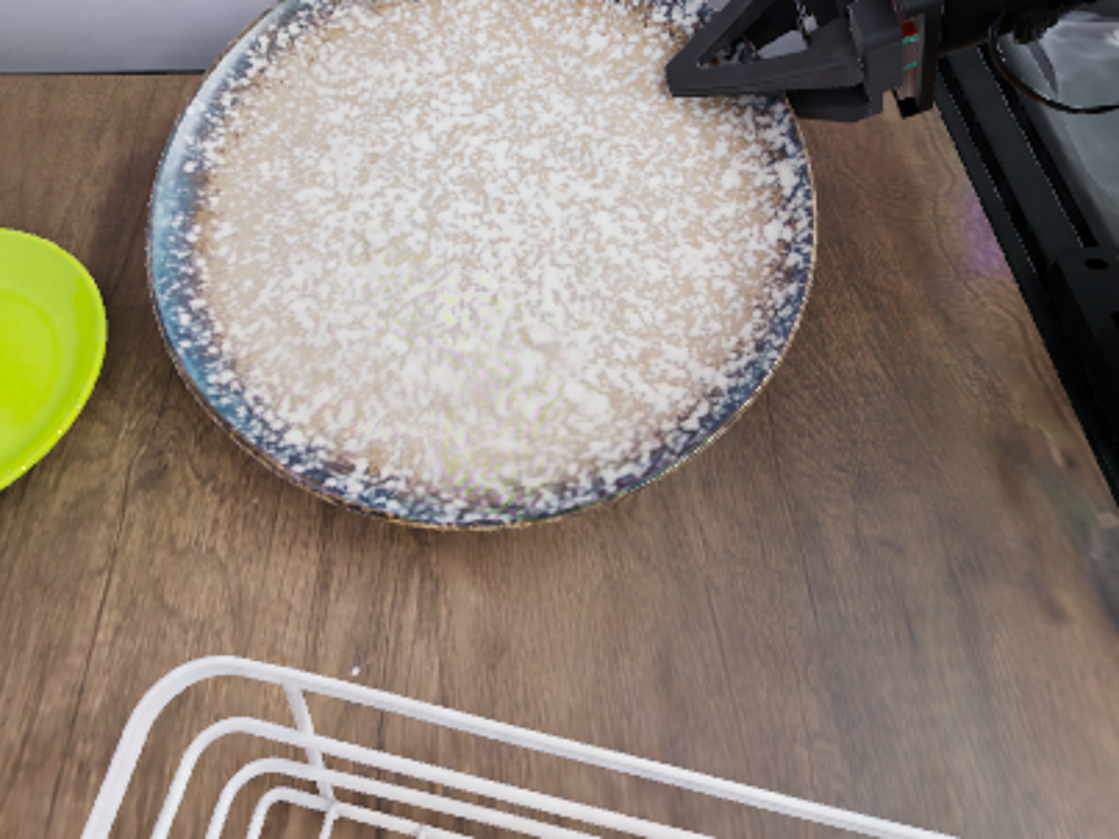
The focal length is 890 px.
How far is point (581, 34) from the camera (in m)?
0.406
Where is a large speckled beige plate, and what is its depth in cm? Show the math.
Location: (409, 168)
Opposite edges: (147, 231), (815, 231)
Size in the image = 815 − 147 = 668 px
Physical size ≈ 27.2 cm
Distance from the camera = focal length × physical size / size in the image = 890 × 27.2 / 668 = 36.2 cm
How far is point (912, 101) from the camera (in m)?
0.395
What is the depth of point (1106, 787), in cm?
30.7
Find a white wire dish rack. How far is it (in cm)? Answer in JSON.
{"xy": [426, 712], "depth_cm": 21.1}
